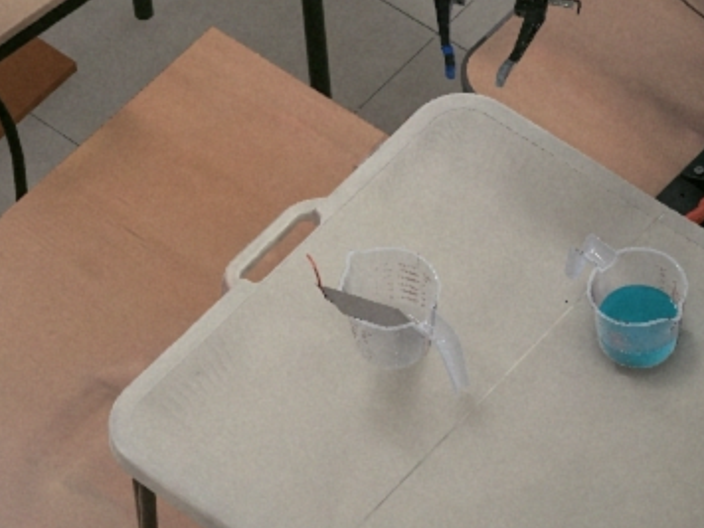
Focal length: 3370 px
<question>what's the real distance the beaker at 641,291 to the metal plate at 362,313
Round it.</question>
<answer>0.3 m.</answer>
<question>Which has the larger depth value, the point at 131,18 or the beaker at 641,291?</question>
<answer>The point at 131,18.</answer>
<question>Let me know the depth of the point at 119,349. Round it.</question>
<answer>3.5 m.</answer>
<question>please estimate depth for the metal plate at 362,313
Round it.</question>
<answer>3.1 m.</answer>
<question>Let me know the depth of the point at 701,147. Round it.</question>
<answer>3.6 m.</answer>
